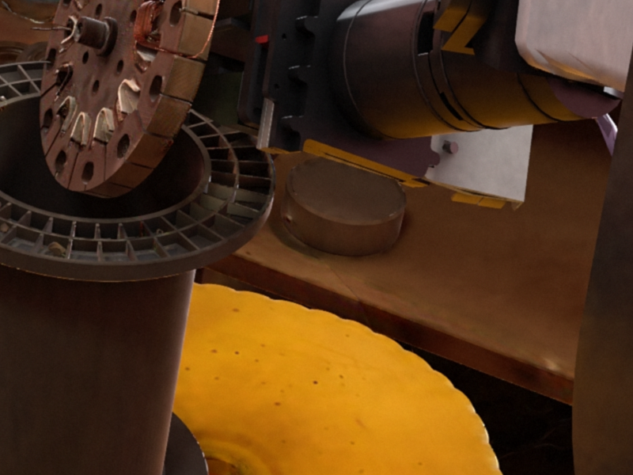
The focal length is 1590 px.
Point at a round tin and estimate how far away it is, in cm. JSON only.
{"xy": [312, 199], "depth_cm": 104.8}
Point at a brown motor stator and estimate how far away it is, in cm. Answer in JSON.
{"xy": [137, 9], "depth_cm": 63.1}
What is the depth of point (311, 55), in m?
0.613
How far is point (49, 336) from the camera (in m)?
0.662
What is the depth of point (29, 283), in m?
0.650
